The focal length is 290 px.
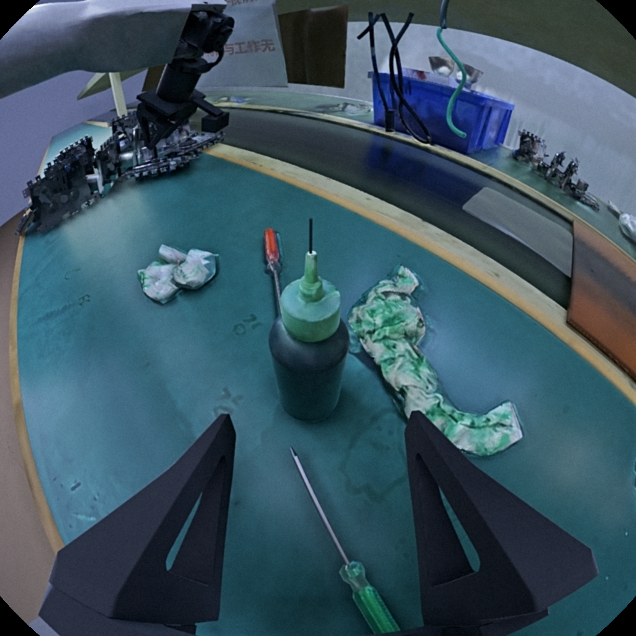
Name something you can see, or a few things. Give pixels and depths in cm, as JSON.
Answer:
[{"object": "green handled screwdriver", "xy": [372, 609], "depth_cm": 8.3}, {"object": "crumpled white cloth", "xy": [157, 276], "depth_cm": 22.0}, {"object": "green patterned cloth", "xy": [396, 361], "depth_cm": 17.0}, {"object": "translucent rectangular sheet", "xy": [488, 205], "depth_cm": 35.5}]

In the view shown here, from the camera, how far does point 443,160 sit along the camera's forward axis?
487 mm

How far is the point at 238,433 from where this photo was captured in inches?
5.98

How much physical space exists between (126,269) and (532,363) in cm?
37.0

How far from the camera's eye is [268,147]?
0.492 m

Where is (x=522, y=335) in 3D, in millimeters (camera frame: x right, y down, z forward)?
(168, 14, 198)

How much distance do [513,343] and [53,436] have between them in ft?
1.158

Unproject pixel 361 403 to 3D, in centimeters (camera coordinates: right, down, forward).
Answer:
(2.5, 5.0, 16.6)

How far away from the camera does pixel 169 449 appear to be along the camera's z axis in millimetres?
142

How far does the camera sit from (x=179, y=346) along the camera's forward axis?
0.188m

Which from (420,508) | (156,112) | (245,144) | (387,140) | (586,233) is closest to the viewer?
(420,508)

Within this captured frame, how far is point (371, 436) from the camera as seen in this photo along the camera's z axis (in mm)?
152

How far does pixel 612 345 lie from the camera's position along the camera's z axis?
18.3 centimetres

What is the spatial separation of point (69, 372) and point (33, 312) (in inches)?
4.97

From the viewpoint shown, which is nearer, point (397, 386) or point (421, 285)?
point (397, 386)

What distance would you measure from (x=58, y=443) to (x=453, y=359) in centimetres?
28.5

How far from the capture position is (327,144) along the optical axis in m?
0.505
